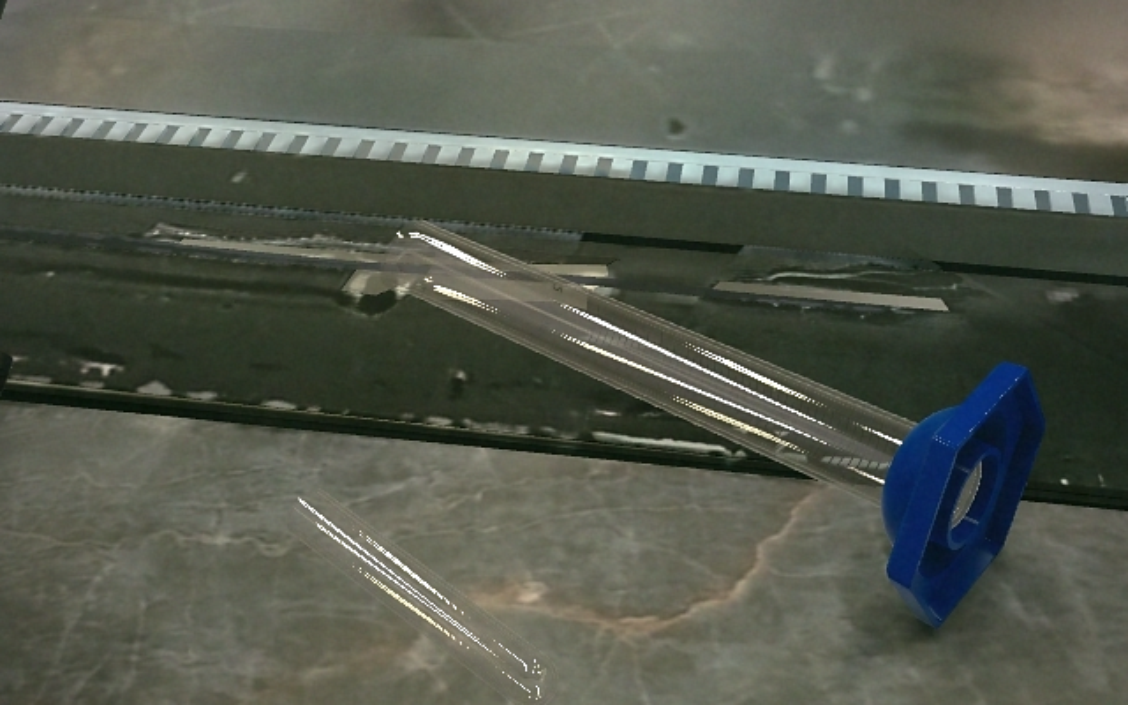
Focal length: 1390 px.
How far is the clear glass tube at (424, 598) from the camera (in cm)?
27.8
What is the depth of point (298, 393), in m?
0.35
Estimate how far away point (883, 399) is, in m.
0.35
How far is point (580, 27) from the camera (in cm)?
49.5
